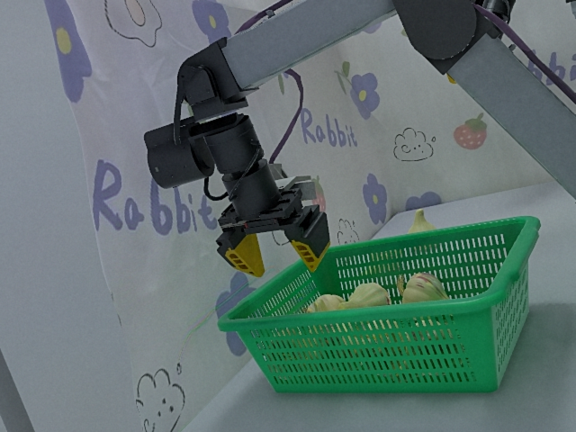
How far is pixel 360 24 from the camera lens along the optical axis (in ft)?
1.929

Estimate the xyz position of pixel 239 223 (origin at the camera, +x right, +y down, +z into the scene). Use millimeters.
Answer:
(-57, 9, 696)

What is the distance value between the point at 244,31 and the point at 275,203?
19.4cm

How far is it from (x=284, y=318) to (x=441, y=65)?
31.0 cm

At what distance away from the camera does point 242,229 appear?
74.2 centimetres

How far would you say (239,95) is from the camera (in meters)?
0.660

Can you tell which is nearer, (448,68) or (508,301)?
(448,68)

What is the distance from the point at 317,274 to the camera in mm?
898

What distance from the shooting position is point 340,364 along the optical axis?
66.3cm

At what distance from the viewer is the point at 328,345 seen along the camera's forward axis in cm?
68.2

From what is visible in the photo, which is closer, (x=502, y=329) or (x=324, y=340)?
(x=502, y=329)

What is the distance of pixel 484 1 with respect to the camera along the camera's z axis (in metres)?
1.160

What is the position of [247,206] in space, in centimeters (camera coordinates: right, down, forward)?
(-4.7, -1.1, 67.6)

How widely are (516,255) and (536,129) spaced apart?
134 mm

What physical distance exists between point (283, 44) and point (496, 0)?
70.7cm

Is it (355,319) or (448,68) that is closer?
(448,68)

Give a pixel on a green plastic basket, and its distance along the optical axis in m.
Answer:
(489, 352), 0.571 m

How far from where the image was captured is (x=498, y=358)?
0.589 m
